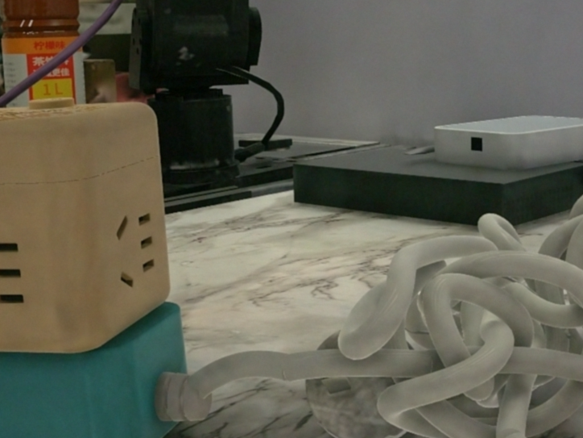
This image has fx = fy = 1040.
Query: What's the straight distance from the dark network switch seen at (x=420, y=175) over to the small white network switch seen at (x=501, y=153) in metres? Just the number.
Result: 0.053
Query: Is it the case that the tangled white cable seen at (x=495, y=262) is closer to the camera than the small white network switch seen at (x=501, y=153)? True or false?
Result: True
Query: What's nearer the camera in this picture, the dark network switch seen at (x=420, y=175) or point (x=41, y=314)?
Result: point (x=41, y=314)
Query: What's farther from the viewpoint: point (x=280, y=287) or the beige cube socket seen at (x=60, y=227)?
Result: point (x=280, y=287)
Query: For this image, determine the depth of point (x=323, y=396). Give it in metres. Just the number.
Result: 0.287
